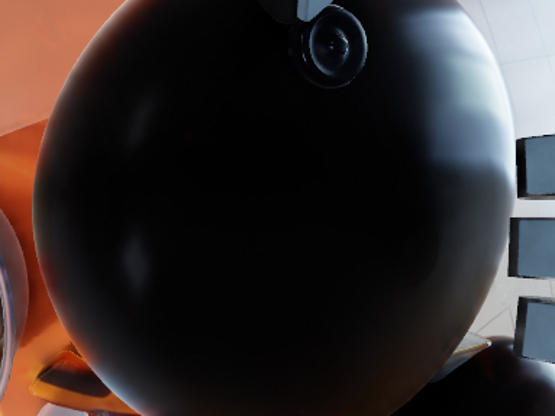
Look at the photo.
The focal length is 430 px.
Of the round black-lidded pot @ (320, 173) and the spot at (36, 365), the camera is closer to the round black-lidded pot @ (320, 173).
Along the camera's viewing axis, the spot at (9, 160) is 37.1 cm out.
Looking at the spot at (302, 279) and the spot at (454, 138), the one further back is the spot at (454, 138).
The depth of the spot at (471, 310) is 20.1 cm.
